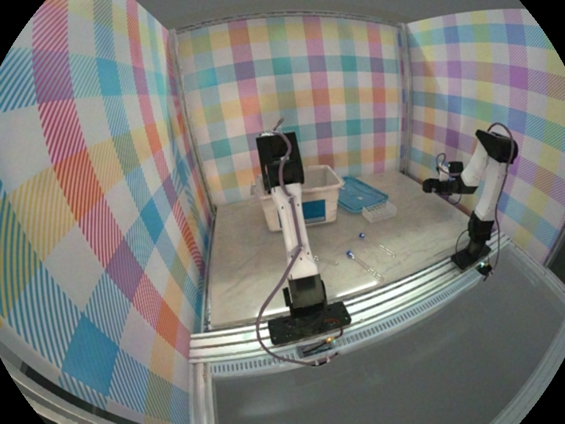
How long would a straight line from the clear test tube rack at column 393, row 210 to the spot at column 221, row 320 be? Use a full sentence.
Taking depth into account, the clear test tube rack at column 393, row 210 and the spot at column 221, row 320 are 0.777m apart.

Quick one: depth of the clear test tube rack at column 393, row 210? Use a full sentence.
In this image, the depth of the clear test tube rack at column 393, row 210 is roughly 0.853m.

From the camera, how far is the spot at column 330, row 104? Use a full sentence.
From the lens, the spot at column 330, row 104 is about 0.993m away.

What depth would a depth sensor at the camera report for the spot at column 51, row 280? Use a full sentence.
As far as I can tell, the spot at column 51, row 280 is 0.143m from the camera.

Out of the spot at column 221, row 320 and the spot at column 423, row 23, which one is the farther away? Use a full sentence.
Seen from the camera, of the spot at column 221, row 320 and the spot at column 423, row 23 the further one is the spot at column 423, row 23.

